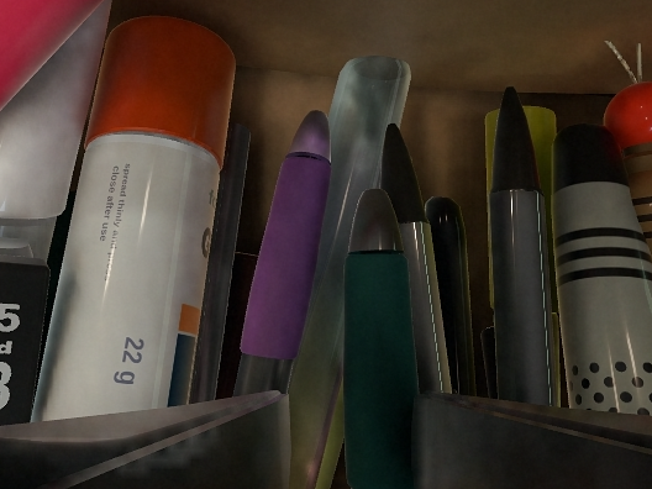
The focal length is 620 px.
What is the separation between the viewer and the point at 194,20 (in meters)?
0.12

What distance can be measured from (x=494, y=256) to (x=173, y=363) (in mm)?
55

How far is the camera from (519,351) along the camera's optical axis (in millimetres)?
93

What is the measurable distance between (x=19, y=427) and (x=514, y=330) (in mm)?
76

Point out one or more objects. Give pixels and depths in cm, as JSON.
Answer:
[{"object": "grey mechanical pencil", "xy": [511, 272], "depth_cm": 9.5}, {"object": "thick grey marker", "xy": [619, 321], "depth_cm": 9.4}, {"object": "purple gripped pen", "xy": [296, 238], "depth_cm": 10.2}]

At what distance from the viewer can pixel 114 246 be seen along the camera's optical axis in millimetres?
100

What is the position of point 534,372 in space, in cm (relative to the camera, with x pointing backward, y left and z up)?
(-9.2, -3.1, -1.9)

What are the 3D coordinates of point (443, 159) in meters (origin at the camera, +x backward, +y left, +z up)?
(-0.137, -0.026, 0.019)

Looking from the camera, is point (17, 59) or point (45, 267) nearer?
point (17, 59)

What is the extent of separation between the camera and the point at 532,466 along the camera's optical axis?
4.0 centimetres

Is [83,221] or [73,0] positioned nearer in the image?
[73,0]

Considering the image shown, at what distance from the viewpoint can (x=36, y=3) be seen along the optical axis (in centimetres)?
6.5

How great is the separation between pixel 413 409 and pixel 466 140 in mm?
72

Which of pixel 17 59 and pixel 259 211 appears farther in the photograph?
pixel 259 211

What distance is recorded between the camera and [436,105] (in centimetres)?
13.8

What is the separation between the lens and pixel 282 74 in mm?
138

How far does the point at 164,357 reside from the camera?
0.326ft

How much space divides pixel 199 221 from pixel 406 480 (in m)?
0.05
